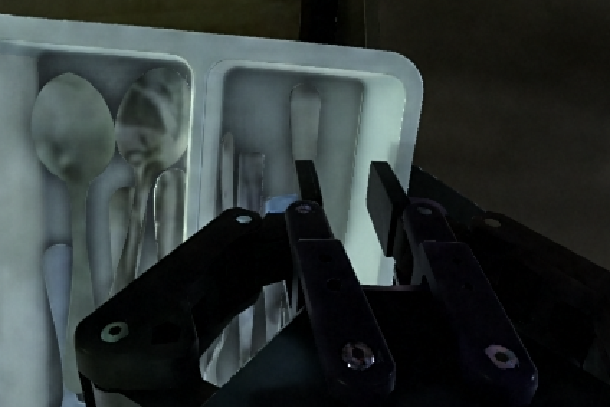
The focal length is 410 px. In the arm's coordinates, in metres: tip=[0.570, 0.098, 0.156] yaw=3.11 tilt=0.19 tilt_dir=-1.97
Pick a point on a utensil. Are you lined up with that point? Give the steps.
Utensil: pixel (253, 200)
Where the gripper would land: (316, 149)
Offset right in the picture ≈ -0.034 m
Offset up in the picture ≈ -0.028 m
Picture right, in the arm's axes = (cos(yaw), sin(yaw)) = (cos(3.11), sin(3.11)) = (-1.000, 0.032)
Picture up, in the arm's axes = (-sin(yaw), cos(yaw)) = (-0.032, -1.000)
Move = offset right · picture right + offset up · picture up = -0.034 · (-1.000, 0.032) + (-0.028) · (-0.032, -1.000) = (0.035, 0.027) m
New position = tip + move = (0.570, 0.098) + (0.035, 0.027) = (0.605, 0.125) m
Length of the move = √(0.035² + 0.027²) = 0.044 m
Lined up (within 0.02 m)? 0.044 ≥ 0.02, so no
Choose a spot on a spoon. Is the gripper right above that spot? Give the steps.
Spoon: pixel (151, 135)
Where the gripper would land: (316, 149)
Offset right in the picture ≈ -0.088 m
Offset up in the picture ≈ 0.007 m
Picture right, in the arm's axes = (cos(yaw), sin(yaw)) = (cos(3.11), sin(3.11)) = (-1.000, 0.032)
Picture up, in the arm's axes = (-sin(yaw), cos(yaw)) = (-0.032, -1.000)
Move = offset right · picture right + offset up · picture up = -0.088 · (-1.000, 0.032) + 0.007 · (-0.032, -1.000) = (0.088, -0.010) m
New position = tip + move = (0.570, 0.098) + (0.088, -0.010) = (0.658, 0.088) m
Length of the move = √(0.088² + (-0.010)²) = 0.089 m
Lined up (within 0.02 m)? 0.089 ≥ 0.02, so no
